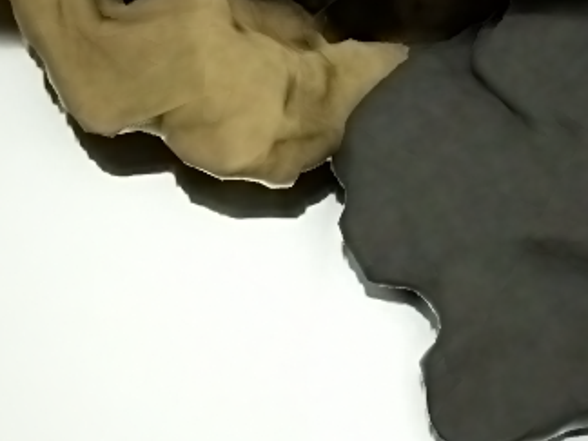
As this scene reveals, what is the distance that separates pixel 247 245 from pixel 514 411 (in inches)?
3.15

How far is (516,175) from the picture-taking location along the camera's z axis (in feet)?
0.892

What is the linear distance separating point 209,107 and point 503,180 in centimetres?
7.2

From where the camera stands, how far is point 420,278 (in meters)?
0.270

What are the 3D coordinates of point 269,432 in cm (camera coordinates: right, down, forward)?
(-0.6, 4.9, 26.5)

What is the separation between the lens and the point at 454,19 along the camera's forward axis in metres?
0.305

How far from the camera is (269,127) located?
26.8 centimetres

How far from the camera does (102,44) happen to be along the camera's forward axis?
11.09 inches

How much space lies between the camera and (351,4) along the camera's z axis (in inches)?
12.12

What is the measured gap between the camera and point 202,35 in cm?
27.5

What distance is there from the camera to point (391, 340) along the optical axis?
0.278 meters

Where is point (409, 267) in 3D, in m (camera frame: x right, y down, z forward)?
(0.027, 0.011, 0.270)
